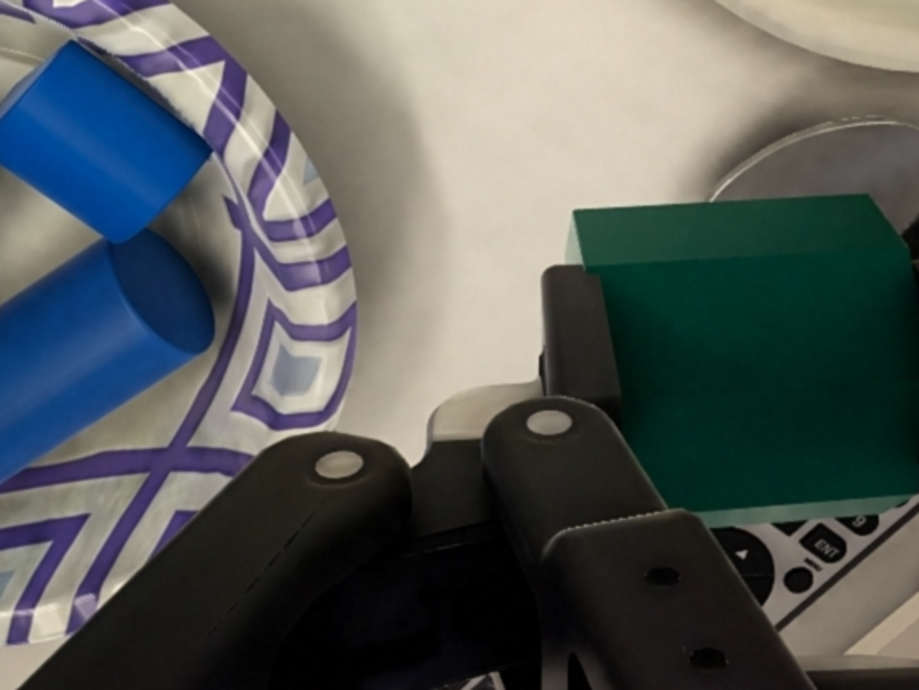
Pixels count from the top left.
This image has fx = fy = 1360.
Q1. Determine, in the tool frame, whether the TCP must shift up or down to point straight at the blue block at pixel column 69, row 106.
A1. Up.

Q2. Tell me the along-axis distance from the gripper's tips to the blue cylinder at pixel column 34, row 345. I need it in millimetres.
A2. Roughly 81 millimetres.

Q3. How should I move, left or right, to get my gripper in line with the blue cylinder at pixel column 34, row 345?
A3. Left.

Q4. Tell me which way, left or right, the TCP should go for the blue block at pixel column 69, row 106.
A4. Left.

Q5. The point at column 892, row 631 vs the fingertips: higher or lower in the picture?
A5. Lower.

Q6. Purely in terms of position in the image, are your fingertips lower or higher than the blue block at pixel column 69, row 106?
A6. Lower.

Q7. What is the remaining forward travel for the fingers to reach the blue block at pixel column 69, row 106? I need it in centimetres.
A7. Roughly 7.0 centimetres.

